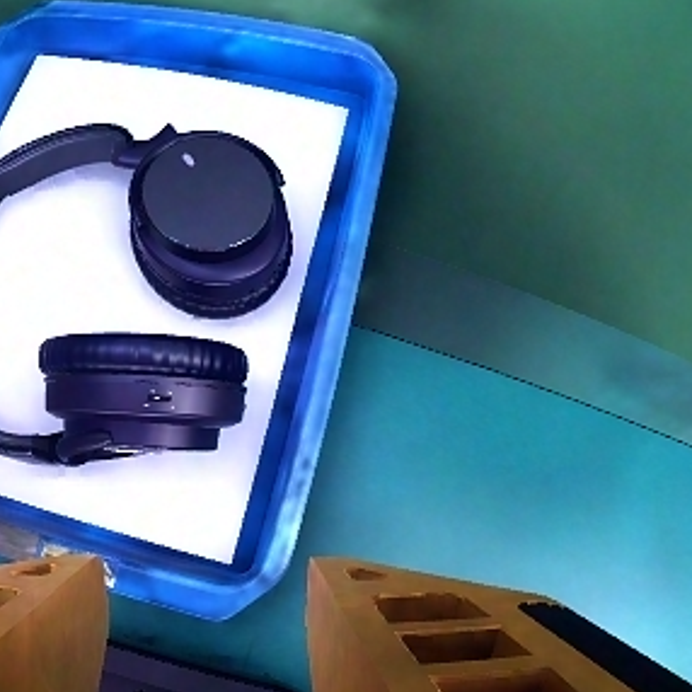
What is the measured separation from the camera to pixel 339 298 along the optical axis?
0.982 feet

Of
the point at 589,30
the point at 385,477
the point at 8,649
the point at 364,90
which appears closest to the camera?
the point at 8,649

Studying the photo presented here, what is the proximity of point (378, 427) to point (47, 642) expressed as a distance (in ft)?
0.86

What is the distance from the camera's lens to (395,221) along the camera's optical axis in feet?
1.16

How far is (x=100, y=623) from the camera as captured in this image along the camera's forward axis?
83mm

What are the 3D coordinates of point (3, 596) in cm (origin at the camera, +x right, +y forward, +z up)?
(-4.1, 6.4, -2.9)

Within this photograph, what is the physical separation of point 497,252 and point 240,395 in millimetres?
179

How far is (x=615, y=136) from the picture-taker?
0.40 metres

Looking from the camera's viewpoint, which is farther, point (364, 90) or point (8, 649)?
point (364, 90)

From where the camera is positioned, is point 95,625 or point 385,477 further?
point 385,477

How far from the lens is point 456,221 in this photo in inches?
14.15

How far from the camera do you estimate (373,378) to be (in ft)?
1.07

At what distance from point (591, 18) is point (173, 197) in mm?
363

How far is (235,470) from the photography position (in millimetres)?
299

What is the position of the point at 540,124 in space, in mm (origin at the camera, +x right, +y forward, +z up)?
(129, 390, 146)

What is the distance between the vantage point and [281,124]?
1.174 feet

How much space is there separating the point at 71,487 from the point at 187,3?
1.067 feet

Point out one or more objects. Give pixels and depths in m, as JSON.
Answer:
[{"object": "black headphones", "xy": [238, 240], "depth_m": 0.283}]
